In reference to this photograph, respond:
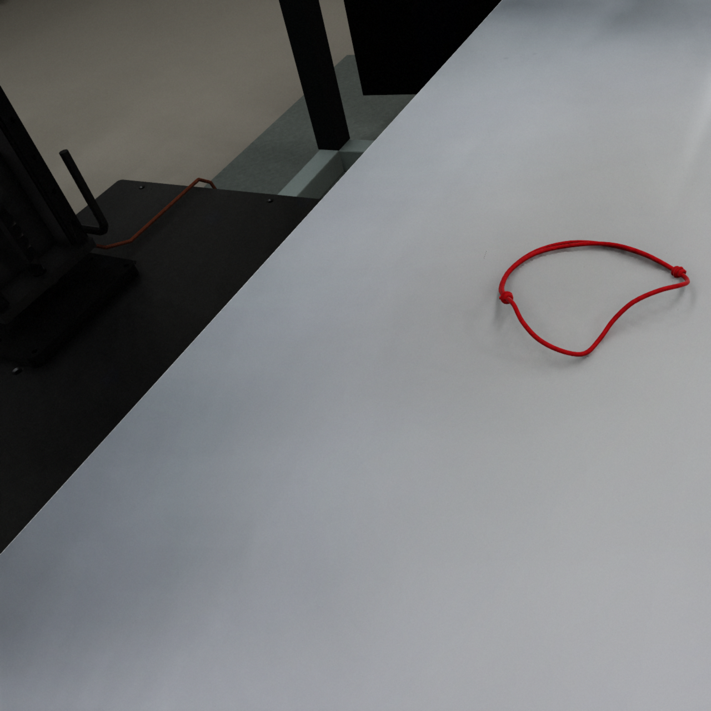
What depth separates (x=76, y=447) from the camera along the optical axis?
594mm

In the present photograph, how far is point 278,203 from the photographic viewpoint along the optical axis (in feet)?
2.728

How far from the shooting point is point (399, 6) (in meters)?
1.488

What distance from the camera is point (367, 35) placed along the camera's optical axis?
1571 mm

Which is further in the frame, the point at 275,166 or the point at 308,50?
the point at 275,166

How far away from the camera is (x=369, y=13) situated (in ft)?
5.034

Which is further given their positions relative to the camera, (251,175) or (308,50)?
(251,175)

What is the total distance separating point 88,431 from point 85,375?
0.269ft

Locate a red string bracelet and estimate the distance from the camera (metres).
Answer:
(681, 273), 0.196 metres

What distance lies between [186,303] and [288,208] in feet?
0.625

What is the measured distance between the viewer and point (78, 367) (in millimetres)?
677

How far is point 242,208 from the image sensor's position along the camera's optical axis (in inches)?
33.11

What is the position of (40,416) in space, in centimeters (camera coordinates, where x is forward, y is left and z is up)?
(63.4, 30.5, -5.9)

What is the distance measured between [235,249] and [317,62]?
843 millimetres

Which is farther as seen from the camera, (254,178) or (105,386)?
(254,178)

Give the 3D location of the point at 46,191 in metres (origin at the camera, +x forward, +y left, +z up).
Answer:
(0.696, 0.328, 0.174)

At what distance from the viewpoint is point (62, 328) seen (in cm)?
70.6

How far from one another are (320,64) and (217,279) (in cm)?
90.7
